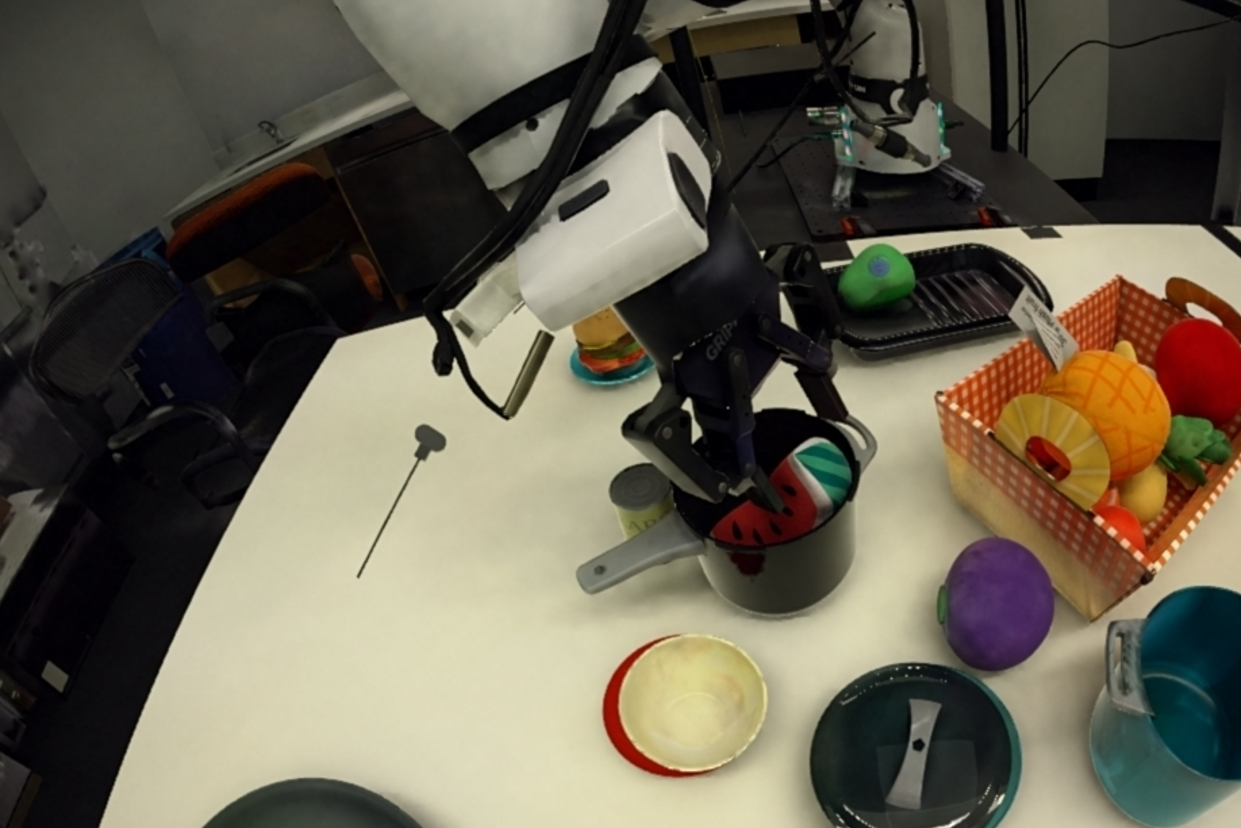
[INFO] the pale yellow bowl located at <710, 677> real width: 81 mm.
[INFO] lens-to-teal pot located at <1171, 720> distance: 263 mm.
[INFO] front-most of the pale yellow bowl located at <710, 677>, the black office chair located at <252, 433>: The pale yellow bowl.
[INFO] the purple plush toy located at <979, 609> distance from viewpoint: 311 mm.
